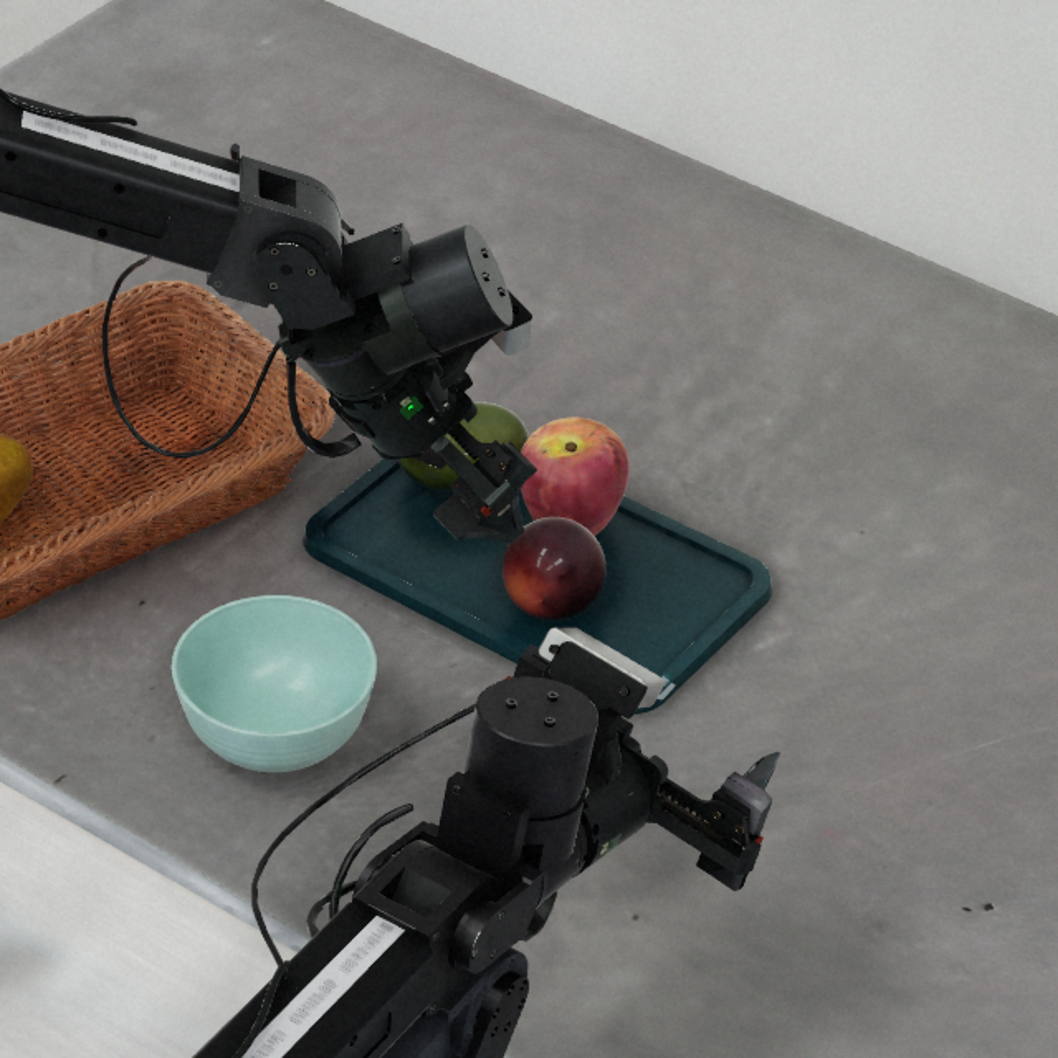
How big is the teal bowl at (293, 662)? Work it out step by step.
Physical size ≈ 11.6 cm
Edge pixels: (173, 683), (373, 683)
Apparent size = 373 - 173 = 200 px
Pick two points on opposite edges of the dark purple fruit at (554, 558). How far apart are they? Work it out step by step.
Physical size ≈ 6.3 cm
Edge pixels: (554, 517), (554, 621)
Apparent size = 621 - 517 = 104 px
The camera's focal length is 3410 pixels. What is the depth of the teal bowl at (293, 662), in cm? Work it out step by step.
Distance = focal length × physical size / apparent size = 3410 × 11.6 / 200 = 197.8 cm
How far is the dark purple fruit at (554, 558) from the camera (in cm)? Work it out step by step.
Distance = focal length × physical size / apparent size = 3410 × 6.3 / 104 = 206.6 cm
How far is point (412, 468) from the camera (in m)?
2.181
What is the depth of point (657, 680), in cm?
173.2
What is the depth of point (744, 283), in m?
2.388
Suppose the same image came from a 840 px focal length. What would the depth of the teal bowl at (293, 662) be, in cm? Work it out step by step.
Distance = focal length × physical size / apparent size = 840 × 11.6 / 200 = 48.7 cm
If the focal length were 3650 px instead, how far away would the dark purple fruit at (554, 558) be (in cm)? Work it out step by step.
Distance = focal length × physical size / apparent size = 3650 × 6.3 / 104 = 221.1 cm
